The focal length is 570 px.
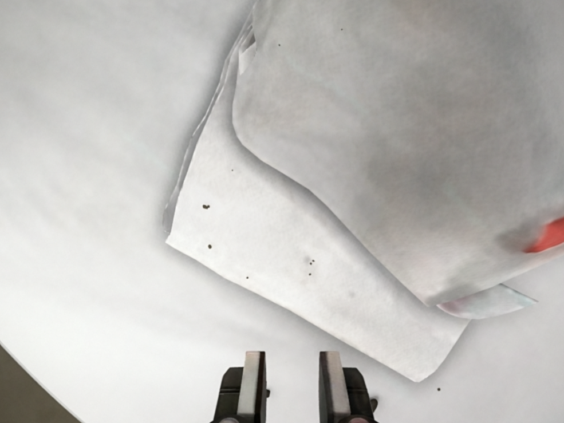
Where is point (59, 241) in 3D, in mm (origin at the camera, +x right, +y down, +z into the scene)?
(-105, 14, 269)

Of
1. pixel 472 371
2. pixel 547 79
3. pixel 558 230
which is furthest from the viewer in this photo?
pixel 472 371

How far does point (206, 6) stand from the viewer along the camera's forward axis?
0.24 meters

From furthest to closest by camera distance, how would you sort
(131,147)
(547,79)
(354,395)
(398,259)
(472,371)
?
1. (472,371)
2. (131,147)
3. (398,259)
4. (547,79)
5. (354,395)

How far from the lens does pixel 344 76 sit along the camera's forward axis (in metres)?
0.20

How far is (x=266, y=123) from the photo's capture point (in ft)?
0.71

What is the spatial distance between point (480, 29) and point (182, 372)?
0.692ft

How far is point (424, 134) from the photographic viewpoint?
201 mm

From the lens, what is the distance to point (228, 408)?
0.16 meters

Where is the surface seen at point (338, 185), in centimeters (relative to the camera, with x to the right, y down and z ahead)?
(2.2, -1.0, 22.3)

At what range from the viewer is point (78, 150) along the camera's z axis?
25.7cm

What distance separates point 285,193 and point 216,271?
4.6 cm

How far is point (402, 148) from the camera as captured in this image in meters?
0.21

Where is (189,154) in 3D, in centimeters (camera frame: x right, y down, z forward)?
(-4.0, -2.4, 24.4)

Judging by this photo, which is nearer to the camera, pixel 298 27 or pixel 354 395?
pixel 354 395

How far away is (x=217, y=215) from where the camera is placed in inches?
9.47

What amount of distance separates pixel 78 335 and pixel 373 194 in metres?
0.17

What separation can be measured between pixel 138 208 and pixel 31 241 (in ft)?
0.18

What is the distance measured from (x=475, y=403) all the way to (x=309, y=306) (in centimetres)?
11.5

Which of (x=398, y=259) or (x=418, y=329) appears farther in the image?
(x=418, y=329)

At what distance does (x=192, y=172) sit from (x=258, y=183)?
28 millimetres

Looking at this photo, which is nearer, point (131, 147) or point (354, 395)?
point (354, 395)

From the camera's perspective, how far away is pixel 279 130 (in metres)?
0.22
